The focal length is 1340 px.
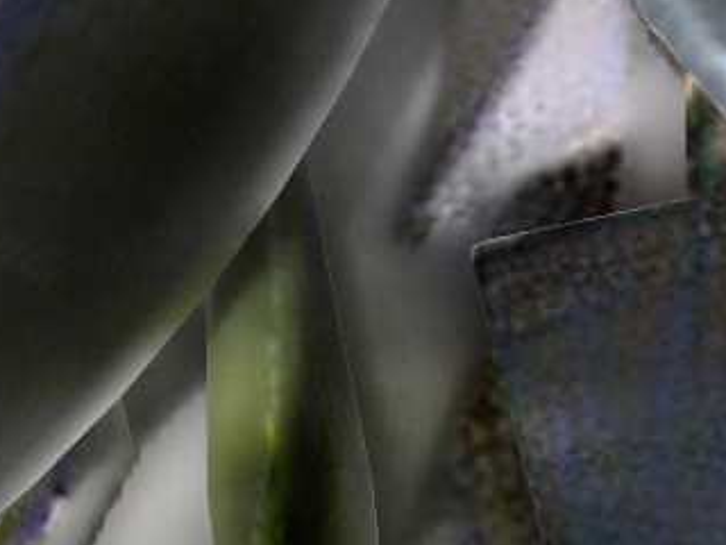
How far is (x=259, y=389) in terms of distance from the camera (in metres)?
0.162

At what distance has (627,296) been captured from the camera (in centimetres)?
15.3

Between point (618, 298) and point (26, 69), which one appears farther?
point (618, 298)

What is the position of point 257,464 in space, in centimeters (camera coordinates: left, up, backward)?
(1.2, -2.3, -15.9)

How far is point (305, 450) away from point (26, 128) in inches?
2.48

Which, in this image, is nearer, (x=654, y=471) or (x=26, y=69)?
(x=26, y=69)

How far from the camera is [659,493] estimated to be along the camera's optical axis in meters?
0.146

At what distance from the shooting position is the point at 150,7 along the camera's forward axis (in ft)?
0.374

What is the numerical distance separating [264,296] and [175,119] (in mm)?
45

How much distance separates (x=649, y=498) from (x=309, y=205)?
5.7cm

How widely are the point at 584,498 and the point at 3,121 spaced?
0.252 ft

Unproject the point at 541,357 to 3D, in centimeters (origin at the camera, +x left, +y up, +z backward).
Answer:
(-2.0, -1.0, -15.5)

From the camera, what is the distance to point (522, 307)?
15.7 centimetres

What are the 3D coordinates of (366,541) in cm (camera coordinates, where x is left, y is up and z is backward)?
(0.0, -3.2, -16.1)

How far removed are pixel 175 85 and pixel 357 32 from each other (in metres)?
0.033

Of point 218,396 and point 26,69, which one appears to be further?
point 218,396

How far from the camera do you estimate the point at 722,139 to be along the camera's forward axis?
15.4 cm

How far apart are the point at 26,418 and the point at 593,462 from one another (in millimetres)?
61

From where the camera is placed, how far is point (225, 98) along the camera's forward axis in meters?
0.128

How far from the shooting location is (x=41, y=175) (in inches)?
4.51

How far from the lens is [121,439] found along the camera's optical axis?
7.14 inches
